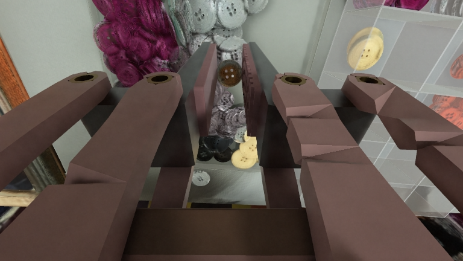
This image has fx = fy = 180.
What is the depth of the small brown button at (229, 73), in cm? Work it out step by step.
Actual size ≈ 1.6 cm
Edges: (229, 59), (229, 86)
Apparent size = 86 - 59 = 27 px
Distance = focal length × actual size / apparent size = 180 × 1.6 / 27 = 10.7 cm
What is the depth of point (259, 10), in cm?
14.8
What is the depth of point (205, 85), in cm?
5.8
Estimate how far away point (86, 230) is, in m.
0.02
